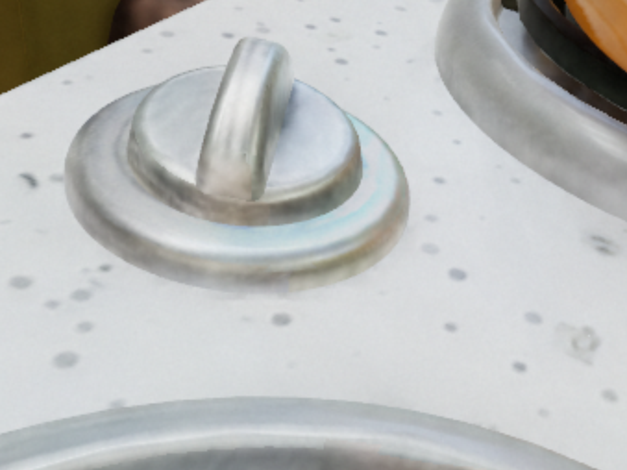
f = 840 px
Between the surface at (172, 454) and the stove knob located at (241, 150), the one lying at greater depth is the stove knob located at (241, 150).
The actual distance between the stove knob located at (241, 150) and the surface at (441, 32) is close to 8.6 centimetres.
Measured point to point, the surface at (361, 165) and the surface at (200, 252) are 3.3 centimetres apart.
